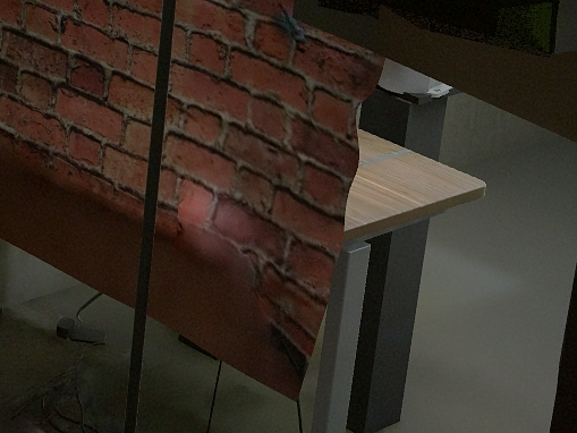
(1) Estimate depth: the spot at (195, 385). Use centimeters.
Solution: Looks like 535 cm.
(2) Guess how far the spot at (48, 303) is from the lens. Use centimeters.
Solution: Maybe 570 cm.
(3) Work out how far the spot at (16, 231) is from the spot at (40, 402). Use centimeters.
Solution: That's roughly 92 cm.
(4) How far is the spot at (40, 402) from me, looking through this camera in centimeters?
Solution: It's about 518 cm away.
